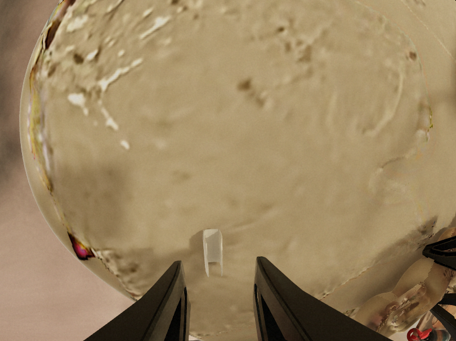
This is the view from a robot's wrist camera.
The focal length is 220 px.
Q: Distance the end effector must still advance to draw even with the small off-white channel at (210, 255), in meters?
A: In the pointing direction, the distance still to close between the jaws and the small off-white channel at (210, 255) is 0.031m.
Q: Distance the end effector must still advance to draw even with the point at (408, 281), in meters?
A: In the pointing direction, the distance still to close between the jaws and the point at (408, 281) is 0.011m.
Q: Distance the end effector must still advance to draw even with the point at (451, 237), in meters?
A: In the pointing direction, the distance still to close between the jaws and the point at (451, 237) is 0.013m.
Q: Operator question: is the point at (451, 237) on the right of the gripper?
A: yes
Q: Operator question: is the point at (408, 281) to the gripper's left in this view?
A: no
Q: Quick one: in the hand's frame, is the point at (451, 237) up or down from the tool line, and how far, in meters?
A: The up/down offset of the point at (451, 237) from the tool axis, in the gripper's own frame, is 0.015m down.
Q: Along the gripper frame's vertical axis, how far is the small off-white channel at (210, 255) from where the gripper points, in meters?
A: The up/down offset of the small off-white channel at (210, 255) from the tool axis, in gripper coordinates, is 0.017m down.
